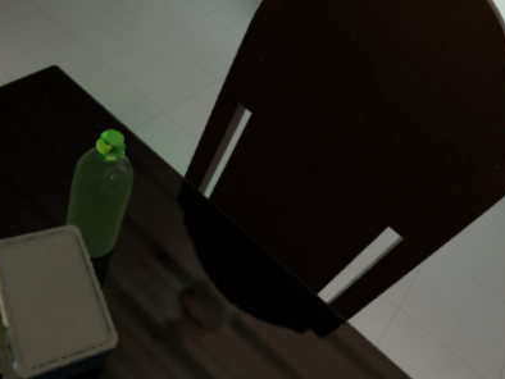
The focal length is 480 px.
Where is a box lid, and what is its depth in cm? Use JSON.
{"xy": [55, 284], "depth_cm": 57.0}
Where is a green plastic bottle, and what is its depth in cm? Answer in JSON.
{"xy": [91, 209], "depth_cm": 60.2}
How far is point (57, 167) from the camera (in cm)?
78.2
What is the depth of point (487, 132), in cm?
62.6
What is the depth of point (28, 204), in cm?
72.4
